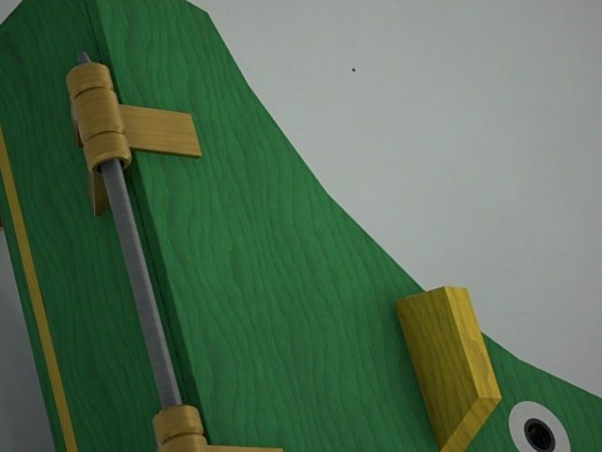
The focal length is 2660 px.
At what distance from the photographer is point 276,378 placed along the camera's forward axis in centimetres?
82.4

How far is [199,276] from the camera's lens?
2.715 ft

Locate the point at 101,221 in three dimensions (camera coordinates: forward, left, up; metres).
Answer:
(0.850, 0.064, 0.001)

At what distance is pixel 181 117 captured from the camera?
85.6cm

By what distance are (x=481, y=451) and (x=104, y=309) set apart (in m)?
0.131

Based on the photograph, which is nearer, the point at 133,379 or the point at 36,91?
the point at 133,379

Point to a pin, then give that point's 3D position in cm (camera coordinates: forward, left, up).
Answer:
(109, 169), at (82.0, 5.9, 1.8)

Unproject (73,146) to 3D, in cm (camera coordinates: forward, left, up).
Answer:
(86.6, 7.4, 2.6)

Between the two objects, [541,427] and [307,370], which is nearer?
[307,370]

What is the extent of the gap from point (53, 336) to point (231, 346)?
7.5cm

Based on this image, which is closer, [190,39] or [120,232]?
[120,232]

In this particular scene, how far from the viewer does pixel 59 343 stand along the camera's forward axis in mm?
863

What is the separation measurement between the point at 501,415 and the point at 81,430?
13.9 centimetres

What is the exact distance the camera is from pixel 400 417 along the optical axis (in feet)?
2.783

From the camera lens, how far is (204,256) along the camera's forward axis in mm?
833

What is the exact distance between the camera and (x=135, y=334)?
0.830 metres

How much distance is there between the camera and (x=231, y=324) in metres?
0.825

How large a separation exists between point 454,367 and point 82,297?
122mm
